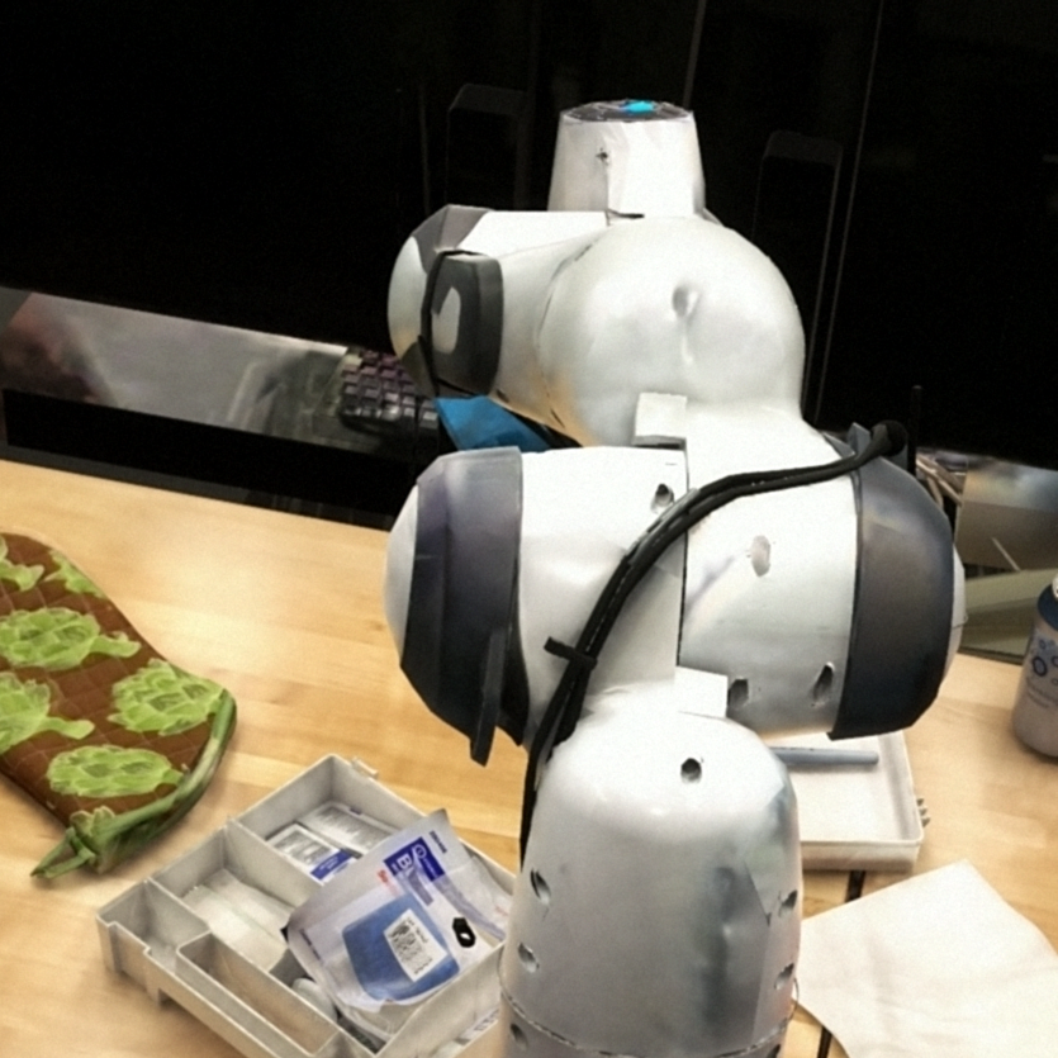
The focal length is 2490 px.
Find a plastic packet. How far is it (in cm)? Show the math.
Position in the image: (408, 912)
Edges: (358, 898), (431, 993)
Size in pixels = sqrt((431 - 358)**2 + (993 - 898)**2) = 120 px
True size ~ 6.9 cm
Distance = focal length * true size / size in pixels = 2490 * 6.9 / 120 = 143.2 cm
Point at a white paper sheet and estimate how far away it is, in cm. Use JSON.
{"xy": [923, 954], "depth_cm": 151.3}
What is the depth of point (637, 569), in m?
0.888
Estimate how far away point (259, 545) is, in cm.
181.3
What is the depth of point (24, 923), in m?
1.518
